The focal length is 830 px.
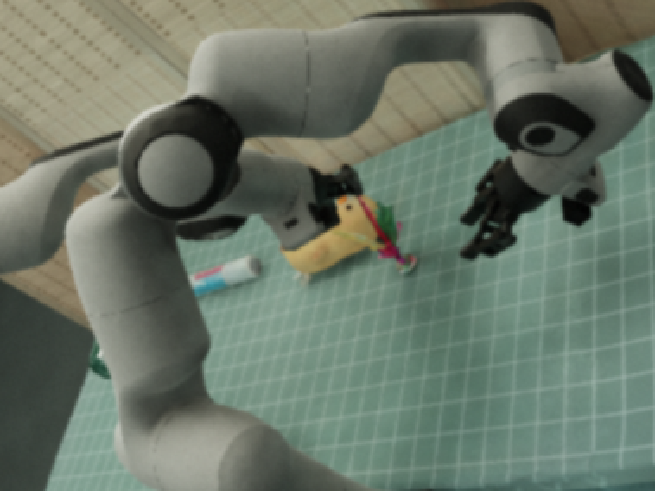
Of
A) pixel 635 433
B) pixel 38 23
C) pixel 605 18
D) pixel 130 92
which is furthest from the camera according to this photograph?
pixel 130 92

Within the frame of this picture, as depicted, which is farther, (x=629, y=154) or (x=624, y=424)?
(x=629, y=154)

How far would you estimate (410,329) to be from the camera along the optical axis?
4.359 feet

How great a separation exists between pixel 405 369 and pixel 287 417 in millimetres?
244

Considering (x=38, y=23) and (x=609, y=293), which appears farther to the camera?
(x=38, y=23)

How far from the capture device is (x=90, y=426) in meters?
1.816

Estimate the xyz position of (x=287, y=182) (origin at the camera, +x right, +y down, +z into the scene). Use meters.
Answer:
(-0.053, -0.085, 1.123)

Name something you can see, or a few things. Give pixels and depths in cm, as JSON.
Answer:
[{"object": "colourful toy", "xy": [384, 227], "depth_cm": 137.6}]

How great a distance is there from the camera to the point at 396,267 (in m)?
1.410

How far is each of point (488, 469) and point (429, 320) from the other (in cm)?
28.6

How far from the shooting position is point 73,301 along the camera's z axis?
7.744 ft

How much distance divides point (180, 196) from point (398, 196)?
32.27 inches

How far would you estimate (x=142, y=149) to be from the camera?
0.754 metres

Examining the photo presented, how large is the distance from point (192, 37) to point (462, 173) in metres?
0.544

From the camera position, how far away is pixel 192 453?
84.7cm

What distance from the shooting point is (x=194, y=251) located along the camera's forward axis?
1.932m

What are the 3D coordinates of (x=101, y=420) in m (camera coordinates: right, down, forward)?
(-0.483, 0.375, 1.799)

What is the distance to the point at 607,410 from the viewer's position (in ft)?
3.352
